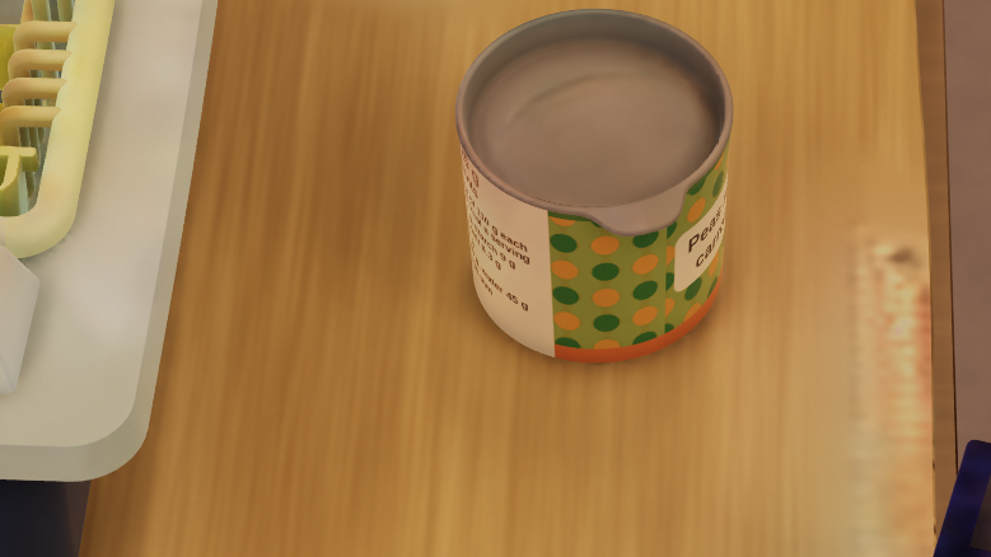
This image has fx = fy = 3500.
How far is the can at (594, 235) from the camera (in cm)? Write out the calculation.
Physical span ~ 8.3 cm
Endpoints: (594, 9), (594, 362)
Apparent span = 362 - 9 = 353 px
Distance = focal length * physical span / apparent span = 3500 * 8.3 / 353 = 82.3 cm
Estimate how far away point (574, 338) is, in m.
0.820
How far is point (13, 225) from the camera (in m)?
0.735
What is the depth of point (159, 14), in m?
0.783
